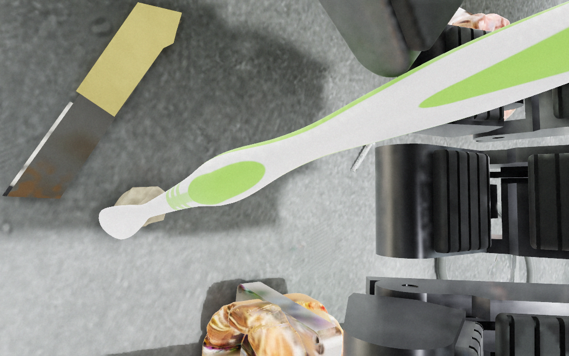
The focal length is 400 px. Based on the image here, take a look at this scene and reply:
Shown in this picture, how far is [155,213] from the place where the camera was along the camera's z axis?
0.467ft

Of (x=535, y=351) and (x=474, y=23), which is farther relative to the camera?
(x=474, y=23)

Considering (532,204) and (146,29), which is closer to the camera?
(532,204)

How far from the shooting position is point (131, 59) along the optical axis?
177 millimetres

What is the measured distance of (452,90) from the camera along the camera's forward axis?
73 mm

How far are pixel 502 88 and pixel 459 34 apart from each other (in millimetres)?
26

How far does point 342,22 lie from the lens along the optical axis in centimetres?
7.7

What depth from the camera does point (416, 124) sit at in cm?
8.1

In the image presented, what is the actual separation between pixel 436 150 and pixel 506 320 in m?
0.034

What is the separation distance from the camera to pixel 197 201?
4.89 inches

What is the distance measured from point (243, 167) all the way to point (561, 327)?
75 millimetres

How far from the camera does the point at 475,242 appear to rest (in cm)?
8.3

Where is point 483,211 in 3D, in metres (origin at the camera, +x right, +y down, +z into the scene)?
(0.042, 0.007, 0.085)

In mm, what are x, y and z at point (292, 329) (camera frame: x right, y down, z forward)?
(3, 64, 170)

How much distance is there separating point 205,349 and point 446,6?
184 millimetres

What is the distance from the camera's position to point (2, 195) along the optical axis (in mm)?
159

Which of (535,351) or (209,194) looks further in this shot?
(209,194)

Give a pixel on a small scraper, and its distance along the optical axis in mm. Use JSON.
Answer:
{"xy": [118, 72], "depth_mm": 175}
